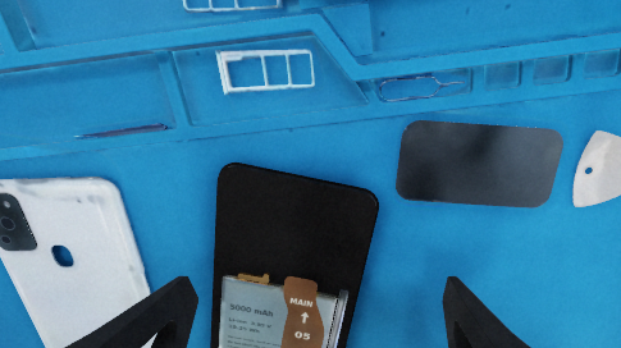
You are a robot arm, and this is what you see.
Q1. How broad is the prying card?
A. 7.2 centimetres B. 3.5 centimetres
A1. B. 3.5 centimetres

Q2. Check the length of the prying card.
A. 4.1 centimetres B. 7.0 centimetres
A2. B. 7.0 centimetres

Q3. How far does the prying card lie from the point of view of this shot?
A. 8.2 centimetres B. 13.9 centimetres
A3. B. 13.9 centimetres

